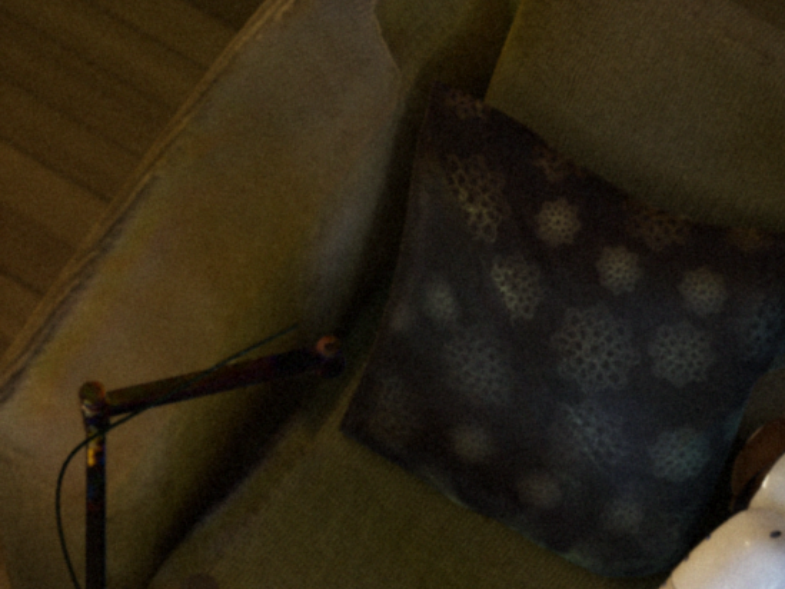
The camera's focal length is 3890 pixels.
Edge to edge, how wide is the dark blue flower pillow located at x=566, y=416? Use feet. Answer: 1.5
